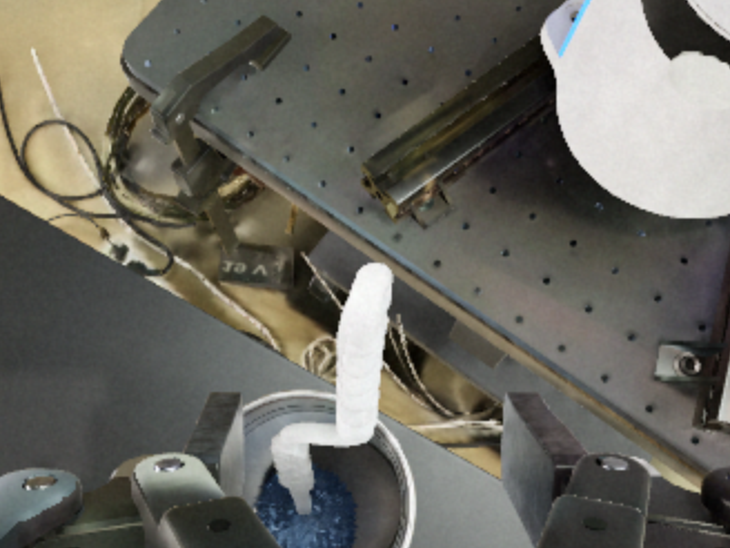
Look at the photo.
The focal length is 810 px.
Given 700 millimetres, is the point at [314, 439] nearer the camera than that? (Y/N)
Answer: Y.
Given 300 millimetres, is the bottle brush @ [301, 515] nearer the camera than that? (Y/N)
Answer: N.
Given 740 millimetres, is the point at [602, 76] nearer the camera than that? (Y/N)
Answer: Y.
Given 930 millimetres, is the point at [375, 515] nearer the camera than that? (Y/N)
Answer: Y.
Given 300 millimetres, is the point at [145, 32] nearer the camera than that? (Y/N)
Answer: N.
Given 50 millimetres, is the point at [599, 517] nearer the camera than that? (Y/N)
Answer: N.
